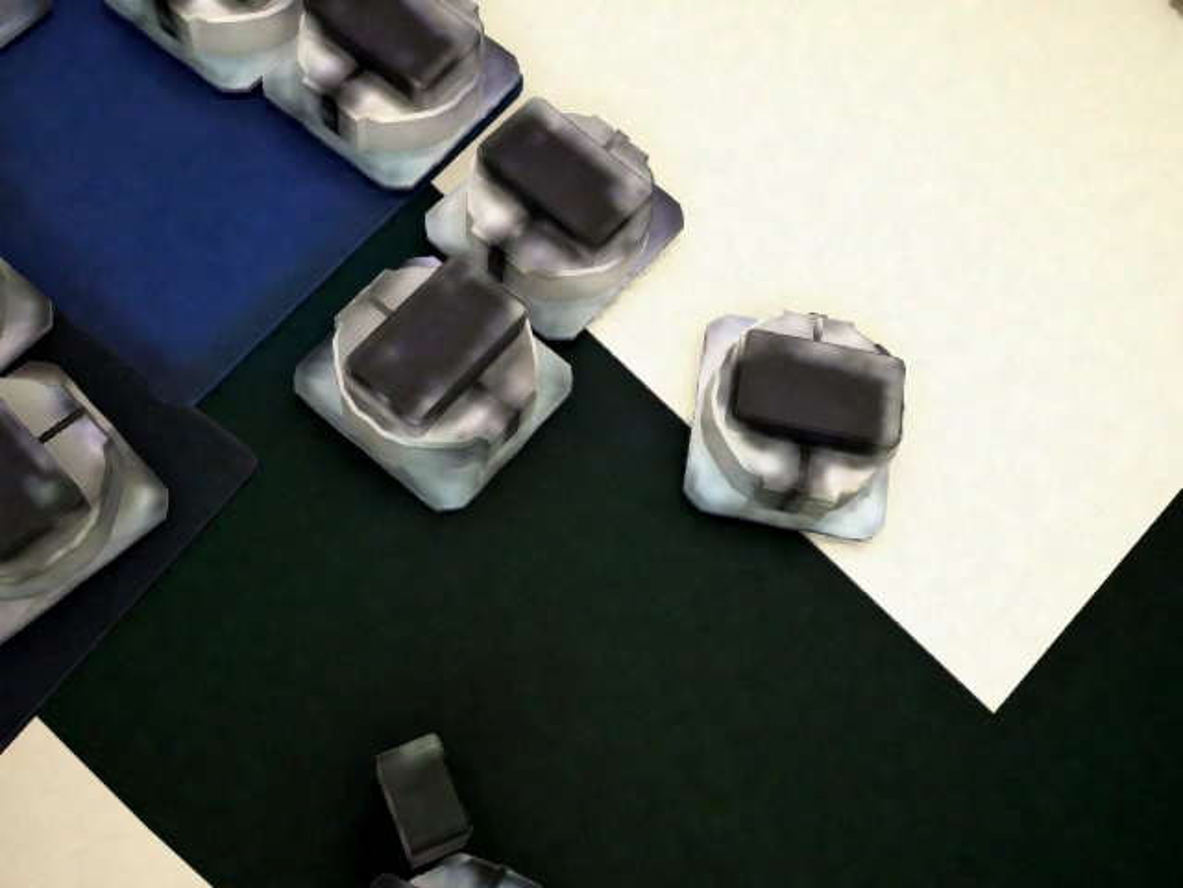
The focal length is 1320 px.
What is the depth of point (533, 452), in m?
0.31
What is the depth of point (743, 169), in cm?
34.2
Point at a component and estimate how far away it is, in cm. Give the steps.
Position in the image: (579, 219)
Opposite edges: (479, 146), (632, 279)
Span in pixels = sqrt((632 - 479)^2 + (279 - 146)^2) = 203 px
Actual span: about 4.9 cm
Distance = focal length * actual span / span in pixels = 1320 * 4.9 / 203 = 31.9 cm
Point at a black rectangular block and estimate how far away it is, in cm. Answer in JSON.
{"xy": [407, 787], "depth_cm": 24.2}
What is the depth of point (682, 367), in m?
0.32
